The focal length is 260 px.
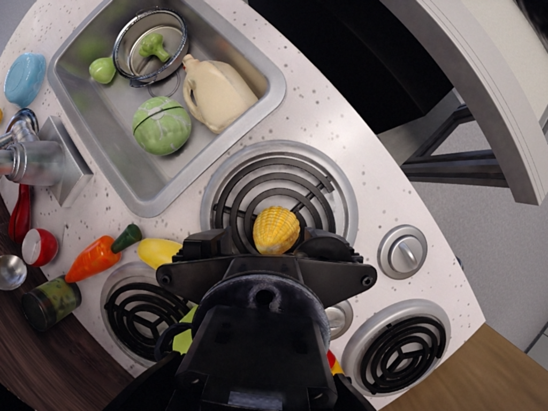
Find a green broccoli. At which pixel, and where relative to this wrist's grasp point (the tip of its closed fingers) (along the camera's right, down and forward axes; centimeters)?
[154, 44], offset (-13.5, -21.5, 6.7)

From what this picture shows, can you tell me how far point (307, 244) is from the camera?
11.9 cm

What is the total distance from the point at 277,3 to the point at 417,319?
1.900 feet

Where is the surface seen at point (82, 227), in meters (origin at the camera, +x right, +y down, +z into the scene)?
(-0.205, 0.023, 0.227)

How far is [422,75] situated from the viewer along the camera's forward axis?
0.338 metres

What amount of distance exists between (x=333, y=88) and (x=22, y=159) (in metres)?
0.286

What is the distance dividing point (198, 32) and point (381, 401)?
503mm

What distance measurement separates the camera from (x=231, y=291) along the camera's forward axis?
65mm

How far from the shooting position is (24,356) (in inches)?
5.58

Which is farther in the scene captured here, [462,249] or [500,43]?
[462,249]

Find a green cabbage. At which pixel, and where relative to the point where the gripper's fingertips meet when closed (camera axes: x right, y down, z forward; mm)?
(162, 122), offset (-101, -105, 47)

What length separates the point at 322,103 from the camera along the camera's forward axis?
8.45 inches

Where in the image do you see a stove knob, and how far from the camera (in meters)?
(401, 258), 0.218 meters

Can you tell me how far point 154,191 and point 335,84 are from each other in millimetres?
463

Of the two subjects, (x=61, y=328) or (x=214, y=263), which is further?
(x=61, y=328)

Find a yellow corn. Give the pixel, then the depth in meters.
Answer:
(269, 235), 0.175 meters

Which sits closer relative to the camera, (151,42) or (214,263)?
(214,263)

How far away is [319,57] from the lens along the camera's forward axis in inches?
19.28

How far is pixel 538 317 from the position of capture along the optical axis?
2.788 feet

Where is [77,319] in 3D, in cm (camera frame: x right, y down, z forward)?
(-24.5, 14.3, 24.0)

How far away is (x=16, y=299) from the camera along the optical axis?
0.570 ft

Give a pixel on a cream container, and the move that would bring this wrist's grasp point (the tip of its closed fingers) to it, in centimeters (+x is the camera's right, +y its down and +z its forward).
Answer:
[219,84], offset (-5.1, -14.8, 6.4)
